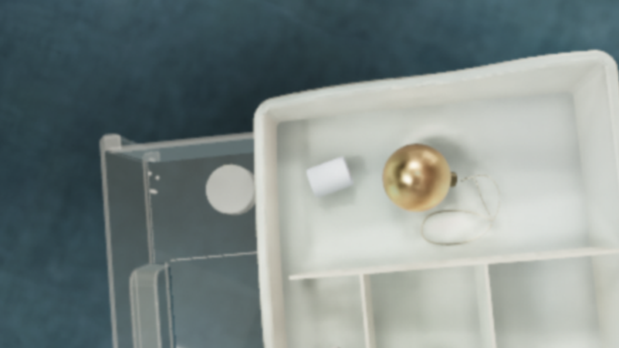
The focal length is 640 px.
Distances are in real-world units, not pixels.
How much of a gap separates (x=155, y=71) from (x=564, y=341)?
1.264 feet

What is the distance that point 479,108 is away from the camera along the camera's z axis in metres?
0.307

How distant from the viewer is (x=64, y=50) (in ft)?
1.818

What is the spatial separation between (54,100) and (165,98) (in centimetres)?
9.4

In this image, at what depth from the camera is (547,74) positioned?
0.266 meters

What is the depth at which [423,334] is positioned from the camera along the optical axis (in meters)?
0.300

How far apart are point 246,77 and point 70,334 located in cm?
25.1

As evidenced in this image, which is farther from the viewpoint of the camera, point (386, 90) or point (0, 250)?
point (0, 250)

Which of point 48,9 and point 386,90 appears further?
point 48,9

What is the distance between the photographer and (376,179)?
312mm

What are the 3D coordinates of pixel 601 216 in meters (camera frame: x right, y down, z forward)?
(0.128, 0.019, 0.272)

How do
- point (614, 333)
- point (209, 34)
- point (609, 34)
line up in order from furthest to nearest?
point (209, 34), point (609, 34), point (614, 333)

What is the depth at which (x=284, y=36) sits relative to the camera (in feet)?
1.725

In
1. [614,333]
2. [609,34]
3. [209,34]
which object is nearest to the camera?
[614,333]

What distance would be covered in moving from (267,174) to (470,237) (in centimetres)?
10.1

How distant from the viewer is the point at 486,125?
12.05 inches

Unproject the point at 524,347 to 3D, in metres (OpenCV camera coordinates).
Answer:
(0.101, 0.082, 0.292)

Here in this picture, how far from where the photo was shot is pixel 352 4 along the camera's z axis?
20.46 inches

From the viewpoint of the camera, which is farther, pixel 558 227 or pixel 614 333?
pixel 558 227

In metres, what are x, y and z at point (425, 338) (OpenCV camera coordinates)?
(0.055, 0.079, 0.300)

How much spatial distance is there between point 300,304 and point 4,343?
33.8cm

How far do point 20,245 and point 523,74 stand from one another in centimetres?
43.9

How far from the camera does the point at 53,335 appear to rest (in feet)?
1.740
